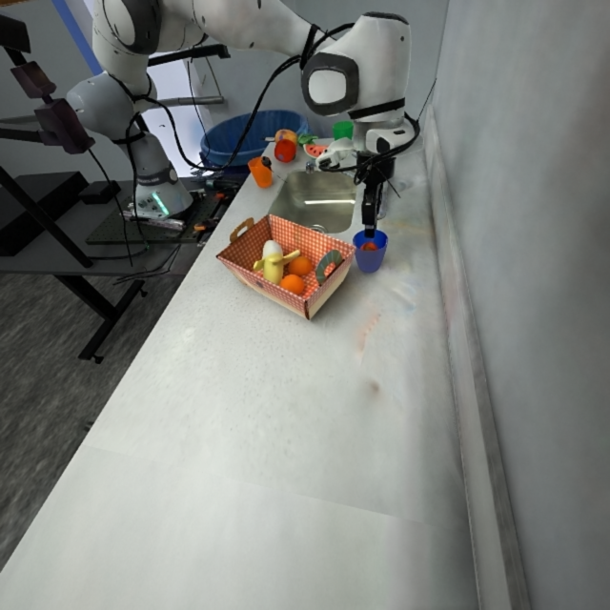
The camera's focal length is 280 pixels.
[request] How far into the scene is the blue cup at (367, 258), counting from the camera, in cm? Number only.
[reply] 62.1
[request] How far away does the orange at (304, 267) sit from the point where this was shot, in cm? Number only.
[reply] 66.5
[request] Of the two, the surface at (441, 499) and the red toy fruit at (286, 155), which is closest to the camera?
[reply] surface at (441, 499)
